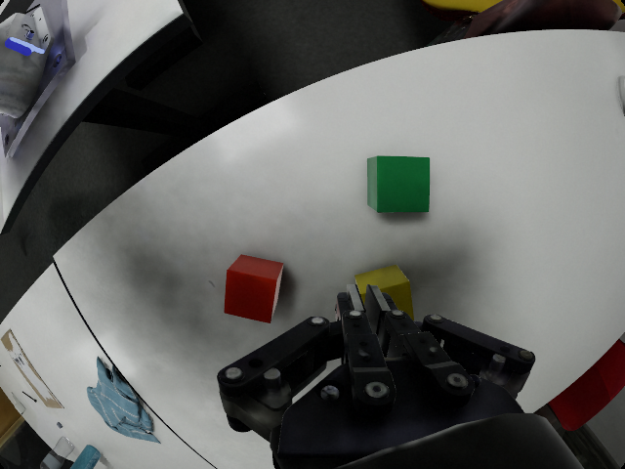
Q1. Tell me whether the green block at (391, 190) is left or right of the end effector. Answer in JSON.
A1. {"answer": "right"}

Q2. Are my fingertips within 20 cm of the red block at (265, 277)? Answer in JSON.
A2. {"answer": true}

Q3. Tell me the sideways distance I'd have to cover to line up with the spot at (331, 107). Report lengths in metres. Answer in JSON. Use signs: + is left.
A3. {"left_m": 0.013}

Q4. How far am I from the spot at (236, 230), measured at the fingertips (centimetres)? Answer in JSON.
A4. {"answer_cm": 17.0}

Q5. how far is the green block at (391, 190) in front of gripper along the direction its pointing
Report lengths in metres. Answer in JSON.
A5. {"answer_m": 0.071}

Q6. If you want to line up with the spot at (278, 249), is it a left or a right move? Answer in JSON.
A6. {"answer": "left"}

